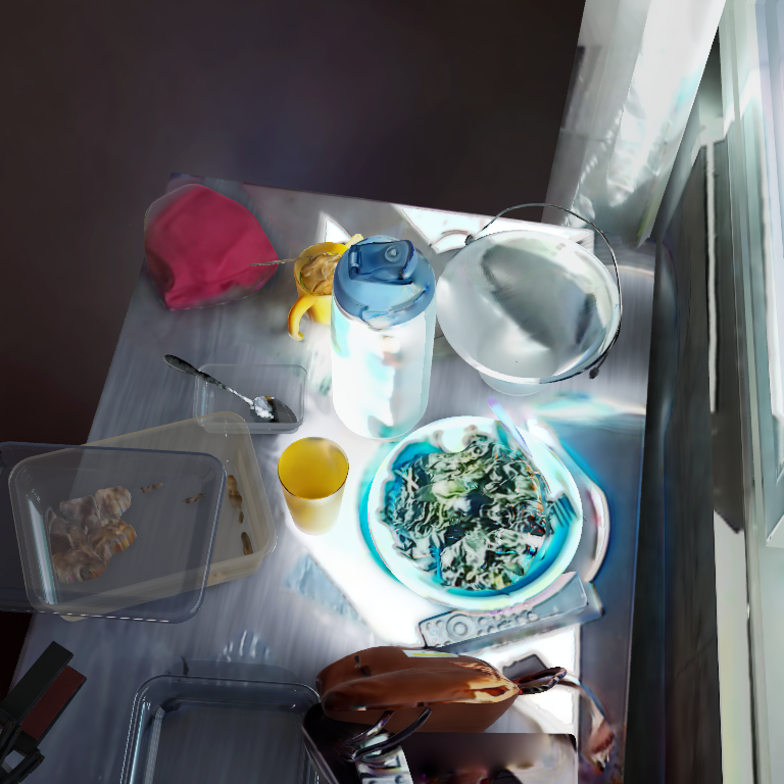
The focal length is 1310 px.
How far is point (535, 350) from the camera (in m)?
1.588
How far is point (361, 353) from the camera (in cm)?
136.1
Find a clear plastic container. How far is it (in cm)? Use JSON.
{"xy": [80, 498], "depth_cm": 127.9}
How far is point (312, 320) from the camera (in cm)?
159.6
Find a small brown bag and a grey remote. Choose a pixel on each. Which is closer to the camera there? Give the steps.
Small brown bag: at (433, 704), depth: about 121.1 cm
Grey remote: at (511, 618), depth: about 139.8 cm
Comparison: 121.1 < 139.8
Answer: small brown bag
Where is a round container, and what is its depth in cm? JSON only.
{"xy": [511, 314], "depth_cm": 158.4}
